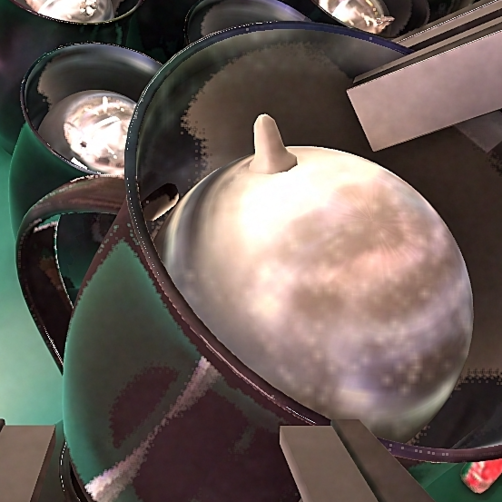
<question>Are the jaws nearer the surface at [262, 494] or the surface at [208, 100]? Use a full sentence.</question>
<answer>Between the surface at [262, 494] and the surface at [208, 100], the end effector is closest to the surface at [262, 494].</answer>
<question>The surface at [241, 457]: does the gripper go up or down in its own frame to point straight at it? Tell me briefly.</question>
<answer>You'd move down.</answer>
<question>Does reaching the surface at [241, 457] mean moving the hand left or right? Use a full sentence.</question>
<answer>To reach the surface at [241, 457], the hand has to go right.</answer>
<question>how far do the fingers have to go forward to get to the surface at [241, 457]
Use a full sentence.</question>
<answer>Depth-wise, along the approach, the surface at [241, 457] lies in front of the fingers by 2.8 in.</answer>
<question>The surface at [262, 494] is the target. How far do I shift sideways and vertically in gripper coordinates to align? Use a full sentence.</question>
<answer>The gripper should go 1.0 in to the right and 1.5 in down.</answer>
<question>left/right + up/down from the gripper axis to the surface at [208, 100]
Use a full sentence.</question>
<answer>Move the gripper 0.5 in to the right and 2.4 in up.</answer>
